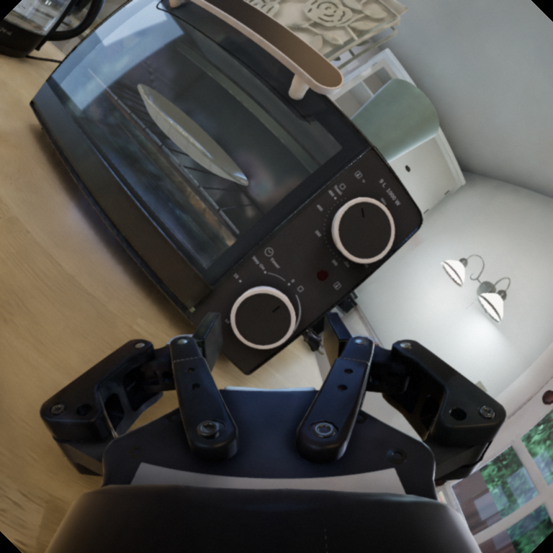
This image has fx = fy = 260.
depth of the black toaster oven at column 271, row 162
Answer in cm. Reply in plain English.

Relative to the camera, the black toaster oven at column 271, row 162 sits at a depth of 16.3 cm.

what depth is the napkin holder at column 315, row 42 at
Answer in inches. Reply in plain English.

In camera coordinates, the napkin holder at column 315, row 42 has a depth of 6.7 in.

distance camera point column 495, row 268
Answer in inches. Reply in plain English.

The estimated depth of point column 495, row 268 from the camera is 45.2 in.

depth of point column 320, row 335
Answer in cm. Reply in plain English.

Point column 320, row 335 sits 193.9 cm from the camera.

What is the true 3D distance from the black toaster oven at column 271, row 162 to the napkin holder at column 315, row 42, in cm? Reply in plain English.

The distance of the black toaster oven at column 271, row 162 from the napkin holder at column 315, row 42 is about 14.7 cm.

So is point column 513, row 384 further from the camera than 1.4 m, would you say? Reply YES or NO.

NO.

